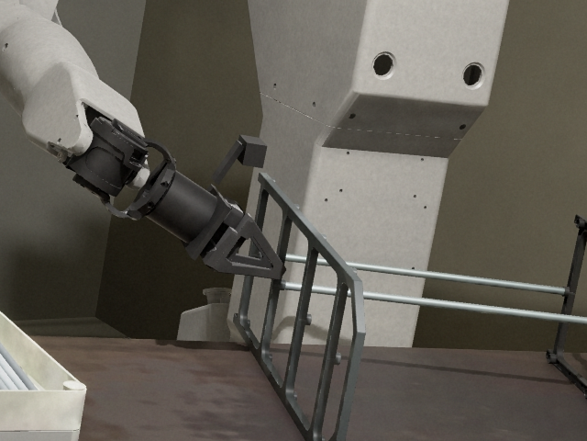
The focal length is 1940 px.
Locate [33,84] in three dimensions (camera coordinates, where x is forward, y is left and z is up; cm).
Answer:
(210.7, 28.3, 14.8)

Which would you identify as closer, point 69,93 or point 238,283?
point 69,93

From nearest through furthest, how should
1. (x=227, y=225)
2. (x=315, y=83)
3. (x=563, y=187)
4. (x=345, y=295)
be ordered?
(x=345, y=295) < (x=227, y=225) < (x=315, y=83) < (x=563, y=187)

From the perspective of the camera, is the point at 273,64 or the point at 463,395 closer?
the point at 463,395

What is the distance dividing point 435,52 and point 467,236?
5.105 feet

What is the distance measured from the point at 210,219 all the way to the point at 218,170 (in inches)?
2.16

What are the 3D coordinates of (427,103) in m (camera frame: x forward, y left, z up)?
(2.218, -0.154, 0.134)

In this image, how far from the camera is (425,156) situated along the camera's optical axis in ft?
7.56

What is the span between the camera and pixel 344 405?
1741 millimetres

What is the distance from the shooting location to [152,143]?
1.98m

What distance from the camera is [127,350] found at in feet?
6.69

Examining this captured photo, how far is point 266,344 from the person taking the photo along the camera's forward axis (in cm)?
206.8

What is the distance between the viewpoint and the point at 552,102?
11.662 feet

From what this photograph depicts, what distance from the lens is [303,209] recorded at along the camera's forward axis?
7.404 feet

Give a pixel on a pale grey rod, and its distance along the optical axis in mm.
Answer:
(456, 279), 2234 mm

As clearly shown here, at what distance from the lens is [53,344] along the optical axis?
2.01 metres

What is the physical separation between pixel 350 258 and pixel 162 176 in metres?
0.38

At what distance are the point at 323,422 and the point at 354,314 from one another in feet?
0.46
